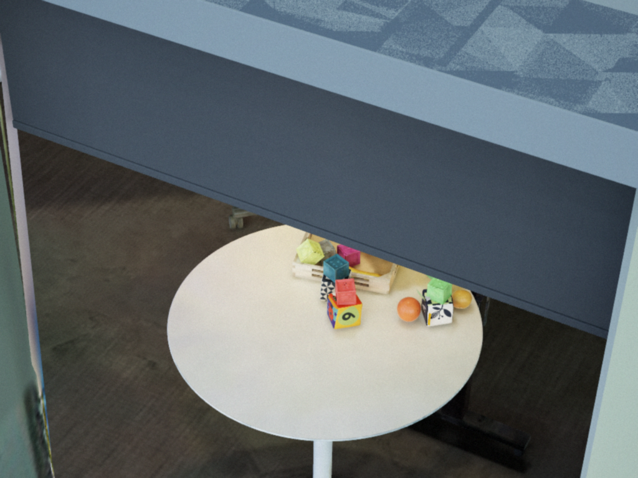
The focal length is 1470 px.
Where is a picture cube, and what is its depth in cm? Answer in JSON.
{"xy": [340, 315], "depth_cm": 419.6}
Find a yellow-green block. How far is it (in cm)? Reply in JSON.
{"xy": [305, 255], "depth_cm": 436.7}
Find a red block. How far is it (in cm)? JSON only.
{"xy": [348, 286], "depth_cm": 417.6}
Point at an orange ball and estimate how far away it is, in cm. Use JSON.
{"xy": [405, 309], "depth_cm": 421.8}
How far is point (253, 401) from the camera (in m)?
4.01
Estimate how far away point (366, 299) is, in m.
4.34
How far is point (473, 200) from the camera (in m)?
2.67
